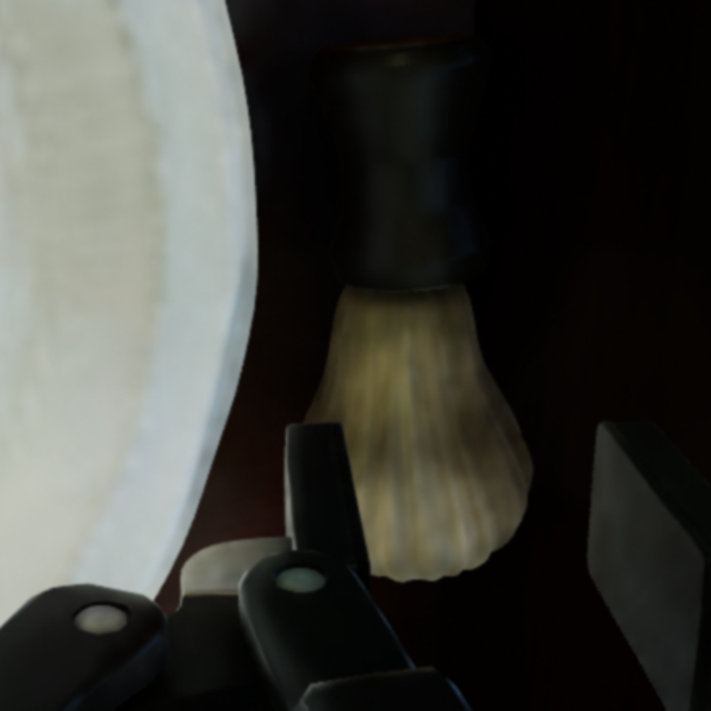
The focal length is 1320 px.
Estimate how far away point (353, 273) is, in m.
0.26
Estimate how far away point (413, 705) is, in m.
0.10
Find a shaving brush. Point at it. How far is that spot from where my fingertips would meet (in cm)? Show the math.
Where the fingertips would meet: at (463, 490), depth ≈ 17.0 cm
Shaving brush: at (411, 417), depth ≈ 25.9 cm
Ahead = object depth − fingertip depth = 25.9 − 17.0 = 8.9 cm
Right of the fingertips ≈ 0.5 cm
Down from the fingertips ≈ -0.3 cm
Distance = √(ahead² + right² + down²) = √(8.9² + 0.5² + (-0.3)²) = 8.9 cm
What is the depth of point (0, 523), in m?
0.23
